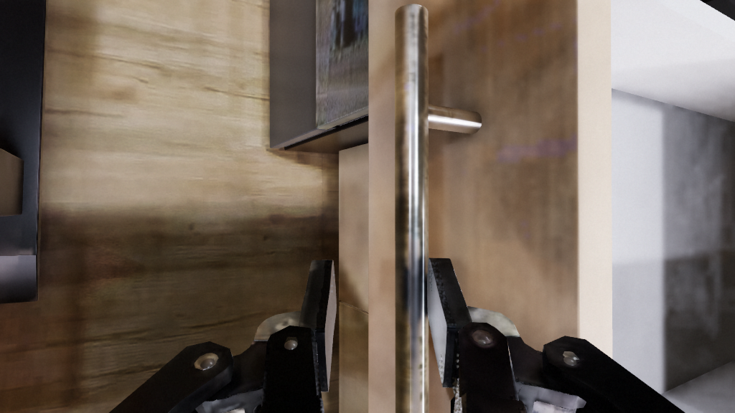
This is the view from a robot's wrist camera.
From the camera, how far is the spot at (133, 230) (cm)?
78.2 centimeters
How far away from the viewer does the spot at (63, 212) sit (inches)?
28.6 inches
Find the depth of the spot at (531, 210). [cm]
14.1 centimeters
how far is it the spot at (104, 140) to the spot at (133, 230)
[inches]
6.8 inches
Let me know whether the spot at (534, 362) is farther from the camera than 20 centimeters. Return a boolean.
False
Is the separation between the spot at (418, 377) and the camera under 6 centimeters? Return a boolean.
False
